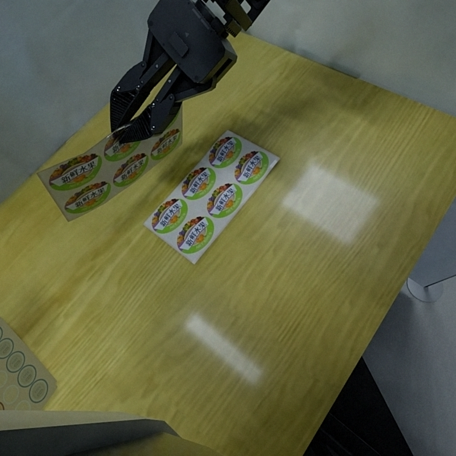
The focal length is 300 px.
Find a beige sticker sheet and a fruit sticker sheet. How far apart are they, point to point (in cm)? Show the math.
Beige sticker sheet: at (2, 320), depth ≈ 43.9 cm
Fruit sticker sheet: at (186, 227), depth ≈ 46.0 cm
Offset in the image plane ≈ 30.3 cm
Depth offset = 46.0 - 43.9 = 2.1 cm
Total distance = √(offset in the image plane² + depth offset²) = √(30.3² + 2.1²) = 30.4 cm
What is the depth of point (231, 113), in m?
0.538
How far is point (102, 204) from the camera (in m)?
0.433
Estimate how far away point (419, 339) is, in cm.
101.8
